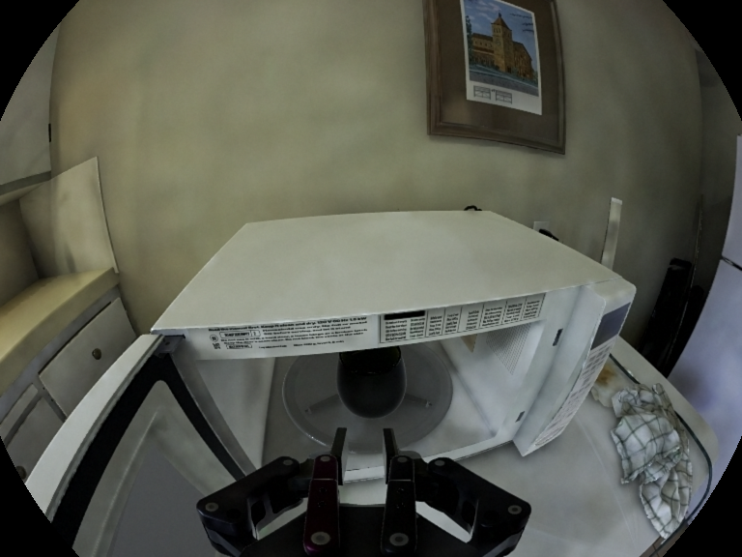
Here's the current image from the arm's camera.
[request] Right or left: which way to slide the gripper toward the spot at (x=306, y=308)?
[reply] left
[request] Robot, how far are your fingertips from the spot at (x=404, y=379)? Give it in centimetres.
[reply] 21.7
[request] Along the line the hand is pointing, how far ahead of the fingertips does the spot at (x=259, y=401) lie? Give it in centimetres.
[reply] 21.0
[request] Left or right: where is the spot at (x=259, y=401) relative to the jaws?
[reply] left
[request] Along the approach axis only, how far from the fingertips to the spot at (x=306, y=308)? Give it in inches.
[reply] 1.8
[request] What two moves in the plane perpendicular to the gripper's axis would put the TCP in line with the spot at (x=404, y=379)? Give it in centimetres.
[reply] right: 5.0 and down: 2.5
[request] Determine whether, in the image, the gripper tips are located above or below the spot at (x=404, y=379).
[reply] below
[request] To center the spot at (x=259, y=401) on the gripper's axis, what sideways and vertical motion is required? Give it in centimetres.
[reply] left: 16.5 and down: 7.0
